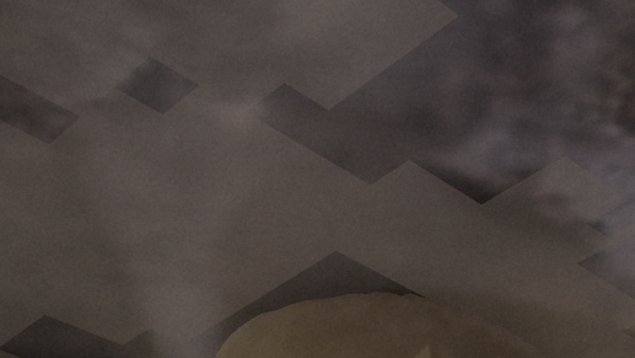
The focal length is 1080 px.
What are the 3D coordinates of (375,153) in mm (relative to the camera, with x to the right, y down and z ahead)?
(5, -2, 94)

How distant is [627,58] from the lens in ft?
0.28

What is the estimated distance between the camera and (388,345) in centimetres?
9.4

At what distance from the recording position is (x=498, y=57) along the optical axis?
84mm

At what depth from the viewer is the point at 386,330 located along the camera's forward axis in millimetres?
96

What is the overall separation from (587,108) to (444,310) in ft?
0.08

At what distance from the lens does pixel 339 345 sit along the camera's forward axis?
9.3 cm

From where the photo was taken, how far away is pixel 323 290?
0.11 m

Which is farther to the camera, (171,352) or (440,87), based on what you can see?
(171,352)

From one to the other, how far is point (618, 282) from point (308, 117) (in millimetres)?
40

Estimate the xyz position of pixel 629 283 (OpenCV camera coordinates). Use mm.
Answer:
(32, 11, 110)

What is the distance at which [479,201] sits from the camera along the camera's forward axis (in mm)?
99

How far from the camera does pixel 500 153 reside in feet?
0.31

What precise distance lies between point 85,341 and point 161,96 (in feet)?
0.14

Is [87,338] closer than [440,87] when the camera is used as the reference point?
No

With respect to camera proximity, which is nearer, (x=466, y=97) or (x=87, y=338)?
(x=466, y=97)

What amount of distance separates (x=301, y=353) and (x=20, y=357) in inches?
1.68

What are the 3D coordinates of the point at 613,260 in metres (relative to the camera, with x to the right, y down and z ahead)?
(0.029, 0.008, 0.107)

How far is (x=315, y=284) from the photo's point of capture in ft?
0.36

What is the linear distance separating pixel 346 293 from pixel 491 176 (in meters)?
0.02
